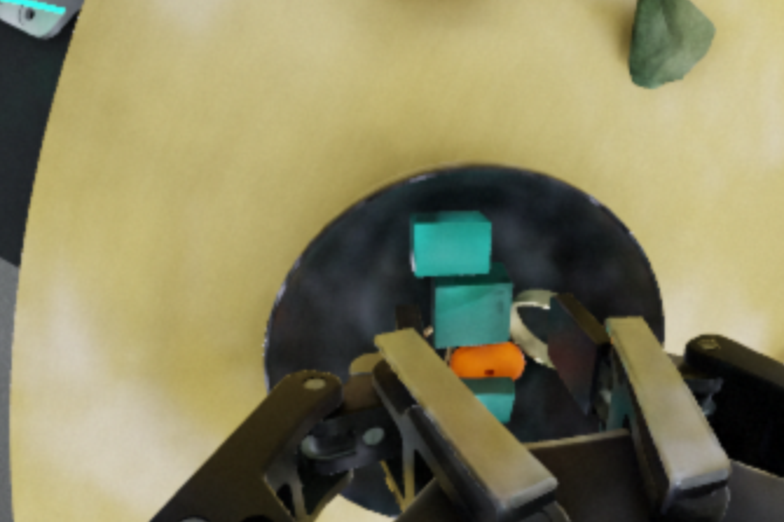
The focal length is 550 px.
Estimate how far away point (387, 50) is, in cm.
24.8
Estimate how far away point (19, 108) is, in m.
0.309
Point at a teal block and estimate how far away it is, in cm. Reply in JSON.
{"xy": [455, 242], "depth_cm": 23.6}
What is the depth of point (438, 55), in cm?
25.1
